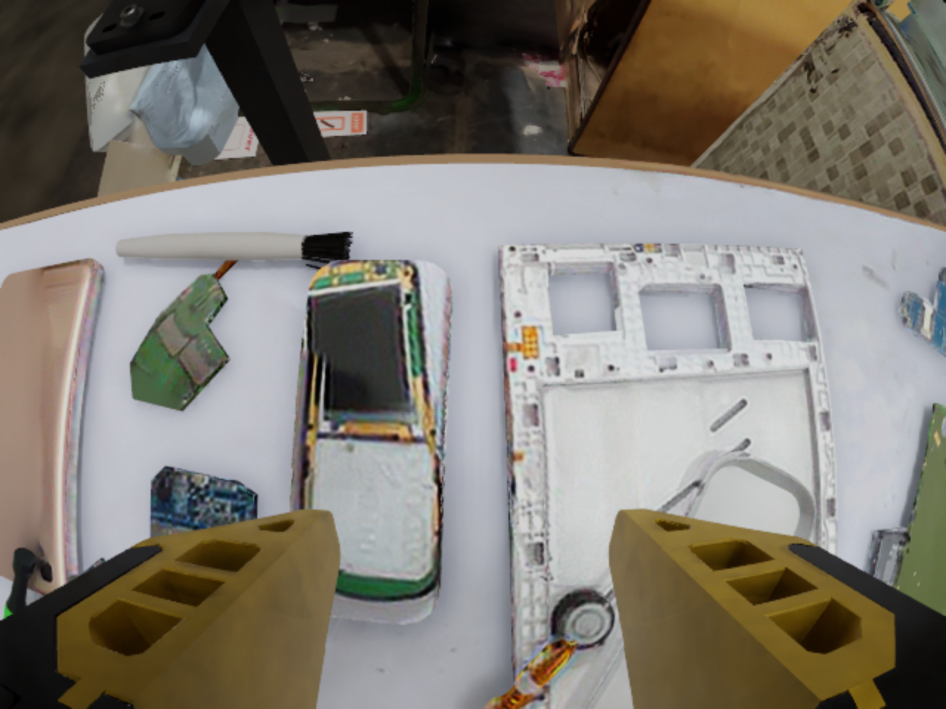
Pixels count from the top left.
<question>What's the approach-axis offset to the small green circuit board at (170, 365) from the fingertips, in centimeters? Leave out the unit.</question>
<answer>7.2</answer>
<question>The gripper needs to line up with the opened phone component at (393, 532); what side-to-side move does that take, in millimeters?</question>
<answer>left by 24</answer>
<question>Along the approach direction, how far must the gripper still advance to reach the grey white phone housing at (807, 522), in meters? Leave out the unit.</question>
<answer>0.030</answer>
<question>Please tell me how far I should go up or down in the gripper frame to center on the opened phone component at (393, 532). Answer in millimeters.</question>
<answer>down by 34</answer>
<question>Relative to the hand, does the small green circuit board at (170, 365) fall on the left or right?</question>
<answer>left</answer>
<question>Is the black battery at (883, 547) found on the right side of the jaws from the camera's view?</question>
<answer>Yes.</answer>
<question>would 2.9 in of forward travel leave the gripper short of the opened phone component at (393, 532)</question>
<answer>No.</answer>
